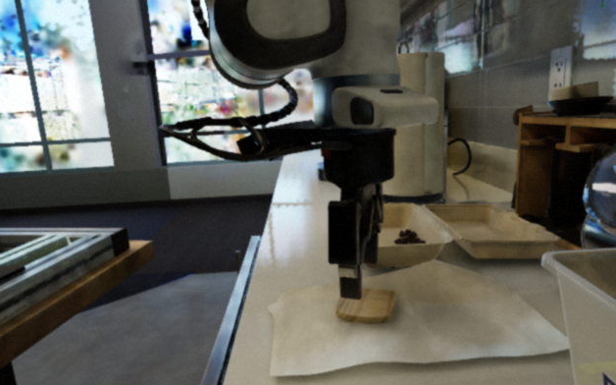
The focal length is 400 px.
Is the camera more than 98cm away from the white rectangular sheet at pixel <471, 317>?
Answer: No.
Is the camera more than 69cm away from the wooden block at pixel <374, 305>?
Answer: No.
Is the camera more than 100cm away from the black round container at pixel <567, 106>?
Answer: No.
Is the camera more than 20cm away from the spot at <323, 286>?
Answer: Yes.
